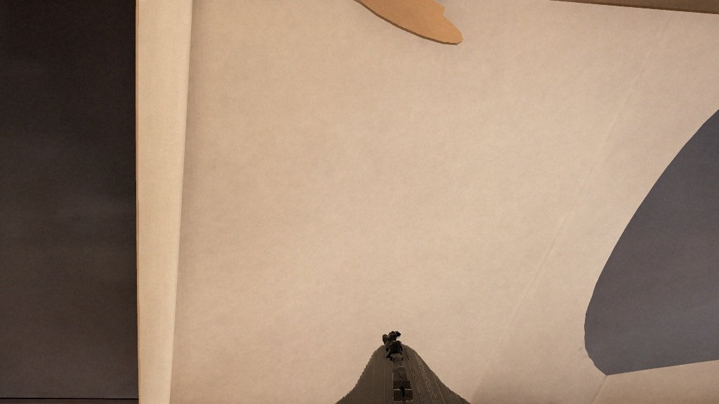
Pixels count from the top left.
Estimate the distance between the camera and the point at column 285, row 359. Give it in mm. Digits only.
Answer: 240
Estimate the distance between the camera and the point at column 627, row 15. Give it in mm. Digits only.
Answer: 177
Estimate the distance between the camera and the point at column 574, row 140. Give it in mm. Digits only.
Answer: 201
